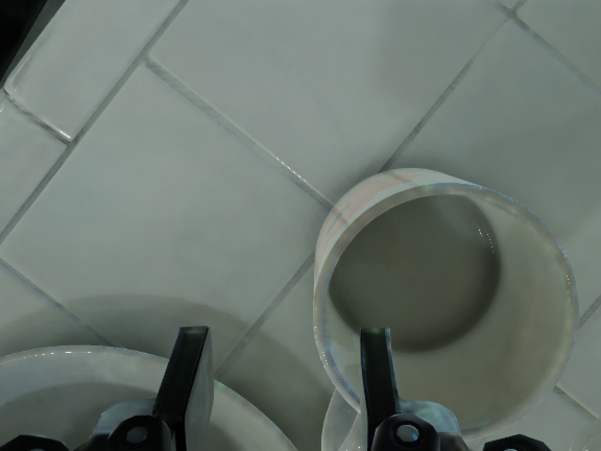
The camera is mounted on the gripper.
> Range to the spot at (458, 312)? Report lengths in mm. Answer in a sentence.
The spot at (458, 312) has a depth from the camera of 332 millimeters.
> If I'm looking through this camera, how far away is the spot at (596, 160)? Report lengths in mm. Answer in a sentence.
The image puts the spot at (596, 160) at a depth of 330 millimeters.
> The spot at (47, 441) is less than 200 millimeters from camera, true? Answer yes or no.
Yes.
